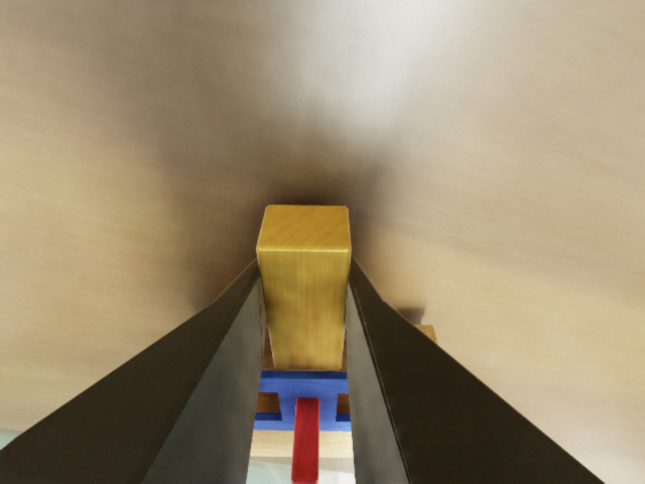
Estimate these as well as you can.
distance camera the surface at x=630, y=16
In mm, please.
About 70 millimetres.
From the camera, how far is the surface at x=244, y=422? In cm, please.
About 7.6 centimetres.
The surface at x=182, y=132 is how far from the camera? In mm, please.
About 88 millimetres.
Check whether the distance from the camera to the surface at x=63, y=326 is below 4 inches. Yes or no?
No.
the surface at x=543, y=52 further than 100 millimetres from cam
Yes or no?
No.
